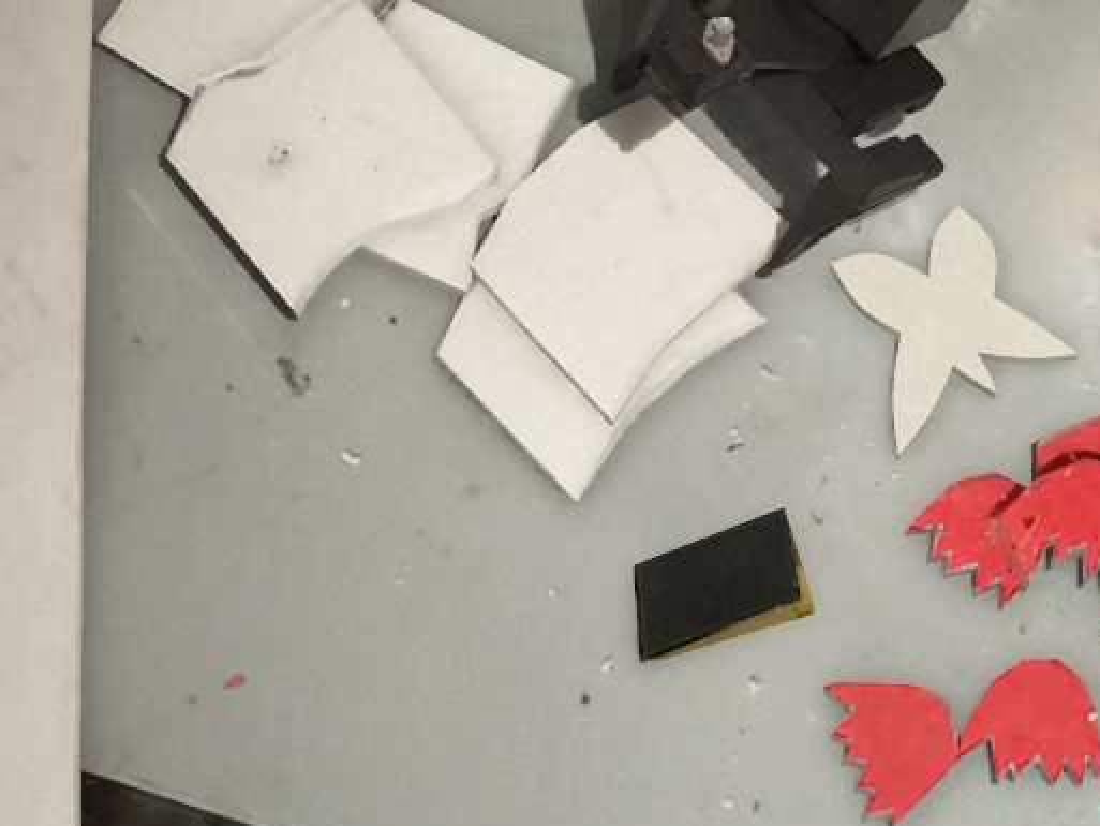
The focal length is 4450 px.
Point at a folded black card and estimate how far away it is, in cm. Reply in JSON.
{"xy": [749, 588], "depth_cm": 183.0}
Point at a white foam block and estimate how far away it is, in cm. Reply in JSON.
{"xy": [637, 254], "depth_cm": 185.7}
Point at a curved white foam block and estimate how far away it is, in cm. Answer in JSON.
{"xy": [494, 363], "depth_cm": 185.5}
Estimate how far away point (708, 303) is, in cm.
185.1
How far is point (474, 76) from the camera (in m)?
1.891
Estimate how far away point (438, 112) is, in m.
1.875
